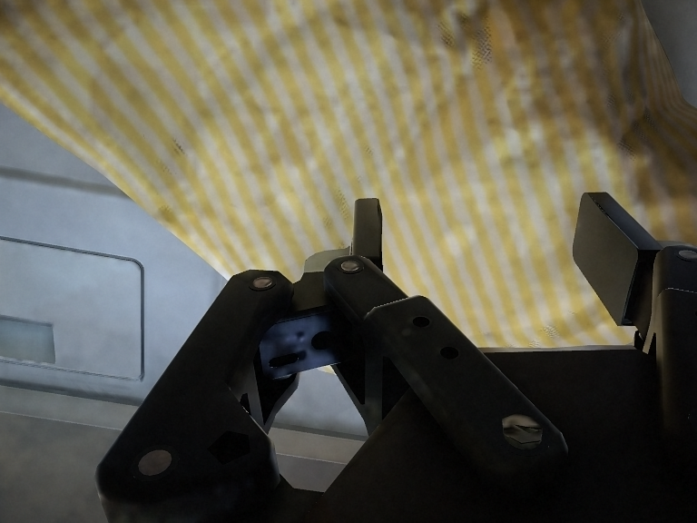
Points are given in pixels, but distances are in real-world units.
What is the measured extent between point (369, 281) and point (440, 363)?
33mm

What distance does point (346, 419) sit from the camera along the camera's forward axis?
0.361 metres

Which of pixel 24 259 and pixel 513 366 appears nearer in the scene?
pixel 513 366

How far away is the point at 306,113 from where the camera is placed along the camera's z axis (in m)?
0.202

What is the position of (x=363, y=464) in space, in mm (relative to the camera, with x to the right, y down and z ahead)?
(2, 28, 79)

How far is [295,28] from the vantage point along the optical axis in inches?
7.51

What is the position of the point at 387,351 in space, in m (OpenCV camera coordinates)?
(0.007, 0.015, 0.097)

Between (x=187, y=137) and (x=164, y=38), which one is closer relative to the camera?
(x=164, y=38)

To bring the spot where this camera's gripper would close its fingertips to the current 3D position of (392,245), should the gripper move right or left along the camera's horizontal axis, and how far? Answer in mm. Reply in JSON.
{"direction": "left", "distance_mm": 20}

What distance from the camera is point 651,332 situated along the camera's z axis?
10.6cm

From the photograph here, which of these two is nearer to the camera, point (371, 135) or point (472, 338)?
point (371, 135)

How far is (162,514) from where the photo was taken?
0.074 metres

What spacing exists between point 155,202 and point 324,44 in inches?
3.36

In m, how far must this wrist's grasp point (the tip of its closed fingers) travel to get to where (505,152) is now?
0.039

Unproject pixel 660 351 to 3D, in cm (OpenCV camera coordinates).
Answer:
(5.0, 1.5, 9.1)

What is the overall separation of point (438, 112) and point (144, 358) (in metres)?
0.232

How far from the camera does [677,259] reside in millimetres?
119

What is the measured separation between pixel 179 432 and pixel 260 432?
0.012 metres

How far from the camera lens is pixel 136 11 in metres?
0.166

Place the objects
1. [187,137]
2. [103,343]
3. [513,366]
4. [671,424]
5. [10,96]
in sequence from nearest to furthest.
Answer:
[671,424], [513,366], [10,96], [187,137], [103,343]

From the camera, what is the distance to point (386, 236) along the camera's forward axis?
224mm

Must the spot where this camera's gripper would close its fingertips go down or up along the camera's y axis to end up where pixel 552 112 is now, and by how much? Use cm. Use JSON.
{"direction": "up", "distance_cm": 3.8}

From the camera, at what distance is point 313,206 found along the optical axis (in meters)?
0.213

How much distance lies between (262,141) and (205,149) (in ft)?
0.071

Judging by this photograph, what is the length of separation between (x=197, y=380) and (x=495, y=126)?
0.470 ft

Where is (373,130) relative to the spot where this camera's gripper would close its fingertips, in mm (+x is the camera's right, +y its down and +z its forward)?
(-29, -35, 33)

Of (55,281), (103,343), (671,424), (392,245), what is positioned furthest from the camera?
(103,343)
